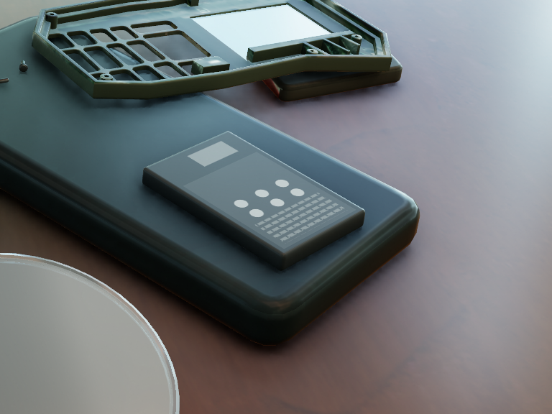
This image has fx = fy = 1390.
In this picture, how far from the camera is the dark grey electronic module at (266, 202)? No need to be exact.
about 38 cm

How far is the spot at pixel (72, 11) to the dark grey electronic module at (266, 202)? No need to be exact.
about 13 cm

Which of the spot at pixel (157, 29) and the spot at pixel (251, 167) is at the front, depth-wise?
the spot at pixel (251, 167)

